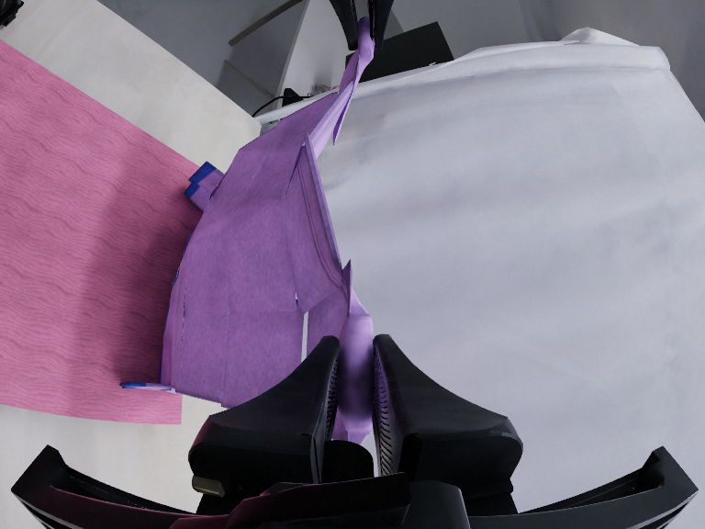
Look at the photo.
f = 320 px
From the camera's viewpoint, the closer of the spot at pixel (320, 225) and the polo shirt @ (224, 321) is the spot at pixel (320, 225).
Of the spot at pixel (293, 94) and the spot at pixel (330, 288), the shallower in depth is the spot at pixel (330, 288).
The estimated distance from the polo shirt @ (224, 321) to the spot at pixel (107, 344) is 237 millimetres.
